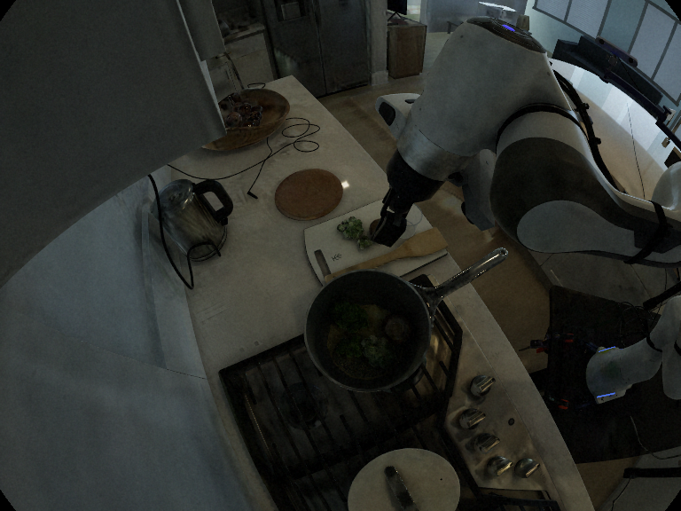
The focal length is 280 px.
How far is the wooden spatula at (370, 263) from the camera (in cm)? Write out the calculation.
True span ≈ 30.0 cm
Endpoints: (324, 281), (442, 236)
Span in pixels = √((442 - 324)² + (281 - 236)²) = 126 px
Depth = focal length × true span / span in pixels = 280 × 30.0 / 126 = 66.7 cm
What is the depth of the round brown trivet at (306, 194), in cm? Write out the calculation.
True span ≈ 18.9 cm
Endpoints: (274, 194), (342, 194)
Span in pixels = 342 - 274 = 68 px
Depth = focal length × true span / span in pixels = 280 × 18.9 / 68 = 77.8 cm
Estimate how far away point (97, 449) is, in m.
0.172
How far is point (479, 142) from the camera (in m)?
0.241
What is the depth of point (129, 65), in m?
0.094
